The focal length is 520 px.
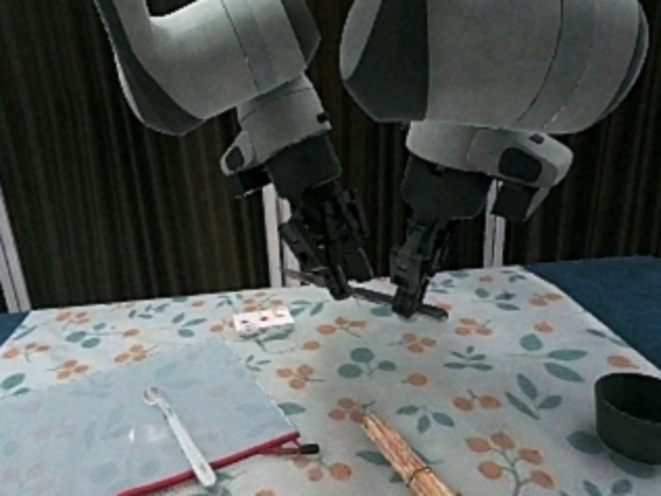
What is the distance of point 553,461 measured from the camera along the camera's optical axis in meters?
0.517

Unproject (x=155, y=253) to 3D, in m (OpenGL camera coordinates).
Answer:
(-0.372, -0.011, -1.026)

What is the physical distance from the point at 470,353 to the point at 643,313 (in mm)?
259

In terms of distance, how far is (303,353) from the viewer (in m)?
0.688

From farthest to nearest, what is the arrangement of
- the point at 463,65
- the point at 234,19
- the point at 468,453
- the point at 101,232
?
the point at 101,232
the point at 468,453
the point at 234,19
the point at 463,65

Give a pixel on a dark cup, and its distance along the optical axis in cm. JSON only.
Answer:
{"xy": [653, 405], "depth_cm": 55.7}

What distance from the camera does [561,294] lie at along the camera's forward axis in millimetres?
829

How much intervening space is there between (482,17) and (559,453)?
408 millimetres

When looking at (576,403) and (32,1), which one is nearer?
(576,403)

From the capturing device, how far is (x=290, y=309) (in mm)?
803

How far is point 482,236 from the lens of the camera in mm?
1393

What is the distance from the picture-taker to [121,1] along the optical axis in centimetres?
35.5

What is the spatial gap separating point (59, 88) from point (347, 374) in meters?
0.721

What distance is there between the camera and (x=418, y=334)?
28.71 inches

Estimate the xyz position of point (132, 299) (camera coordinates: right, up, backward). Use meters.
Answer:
(-0.431, -0.110, -1.048)

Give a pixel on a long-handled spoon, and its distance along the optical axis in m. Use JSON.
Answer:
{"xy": [190, 447], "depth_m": 0.507}

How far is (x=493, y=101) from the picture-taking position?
1.104 feet

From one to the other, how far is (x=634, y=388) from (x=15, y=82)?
1.010 m

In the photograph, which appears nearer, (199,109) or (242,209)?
(199,109)

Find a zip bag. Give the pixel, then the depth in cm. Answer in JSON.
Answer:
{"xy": [49, 457], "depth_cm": 49.7}
